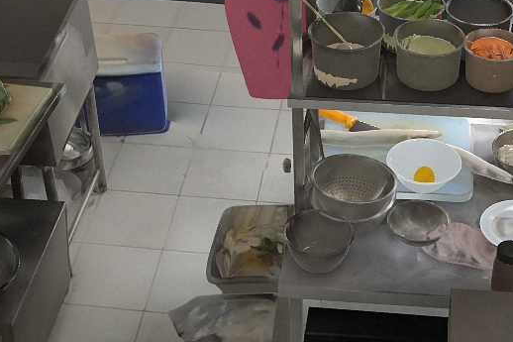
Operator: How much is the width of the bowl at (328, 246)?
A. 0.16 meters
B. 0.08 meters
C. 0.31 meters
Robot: A
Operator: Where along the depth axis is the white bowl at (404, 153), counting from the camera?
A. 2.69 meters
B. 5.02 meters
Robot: A
